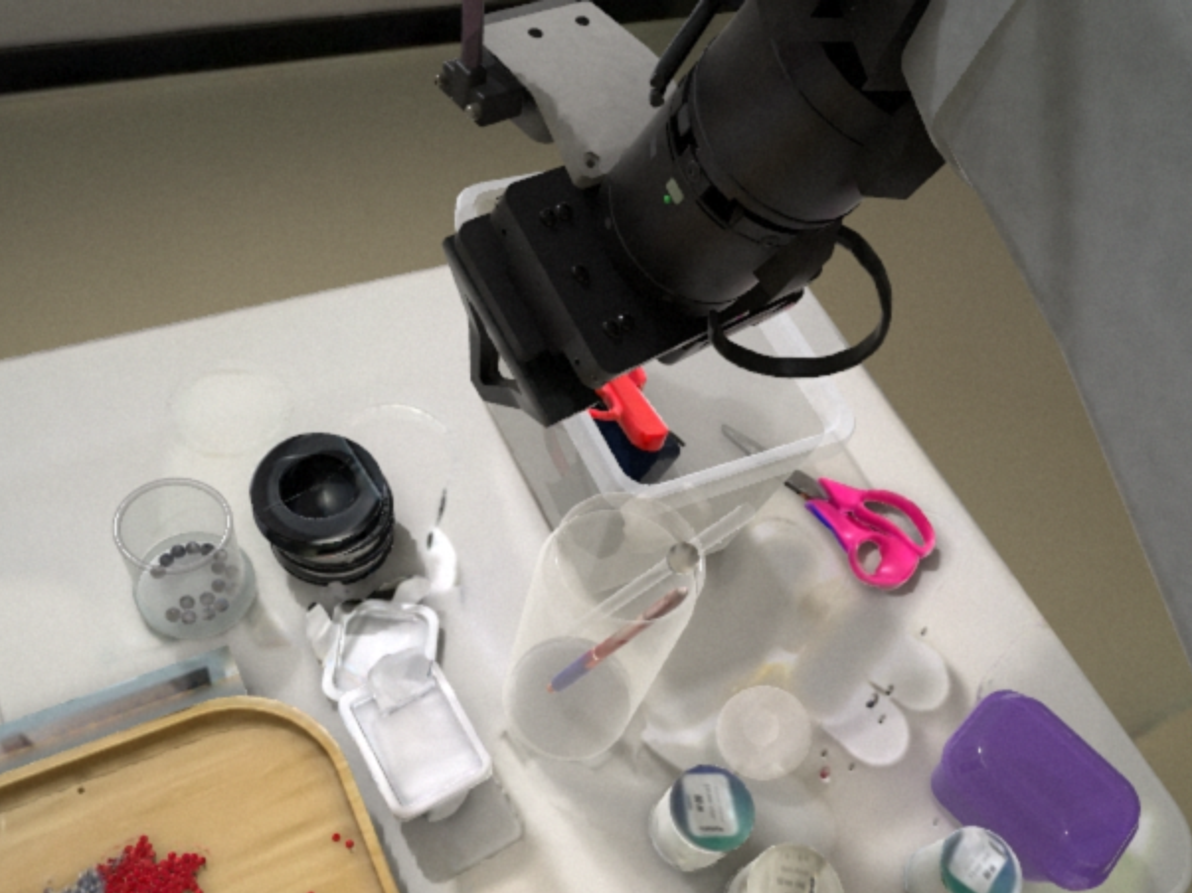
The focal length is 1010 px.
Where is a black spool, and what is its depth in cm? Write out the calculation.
Position in the image: (311, 487)
Edge pixels: (249, 495), (383, 495)
Size in pixels = 383 - 249 = 134 px
Actual size ≈ 7.3 cm
Distance from the camera = focal length * actual size / size in pixels = 1010 * 7.3 / 134 = 55.0 cm
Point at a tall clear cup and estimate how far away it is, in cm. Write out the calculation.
Position in the image: (562, 670)
Edge pixels: (528, 591), (663, 659)
Size in pixels = sqrt((663 - 528)^2 + (659 - 591)^2) = 151 px
Actual size ≈ 7.0 cm
Distance from the camera = focal length * actual size / size in pixels = 1010 * 7.0 / 151 = 46.8 cm
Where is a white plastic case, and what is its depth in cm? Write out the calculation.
Position in the image: (416, 706)
Edge pixels: (376, 661), (454, 811)
Size in pixels = sqrt((454 - 376)^2 + (811 - 661)^2) = 169 px
Actual size ≈ 9.0 cm
Distance from the camera = focal length * actual size / size in pixels = 1010 * 9.0 / 169 = 53.8 cm
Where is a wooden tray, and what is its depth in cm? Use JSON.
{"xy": [220, 779], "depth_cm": 51.2}
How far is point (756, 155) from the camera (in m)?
0.250
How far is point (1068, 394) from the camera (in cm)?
191.8
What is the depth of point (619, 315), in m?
0.308
